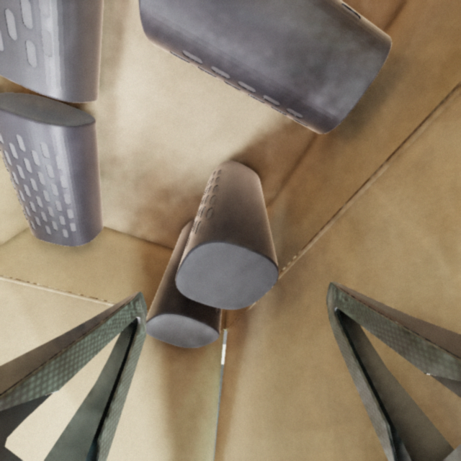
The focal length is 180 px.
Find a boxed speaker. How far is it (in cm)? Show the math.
Location: (243, 270)
Endpoints: (193, 223), (275, 251)
Apparent size = sqrt((275 - 193)^2 + (251 - 223)^2) = 87 px
Real size: about 8.6 cm
Distance = focal length * real size / apparent size = 180 * 8.6 / 87 = 17.8 cm
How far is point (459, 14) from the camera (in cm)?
13.5
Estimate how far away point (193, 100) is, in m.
0.258
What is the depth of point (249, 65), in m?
0.163
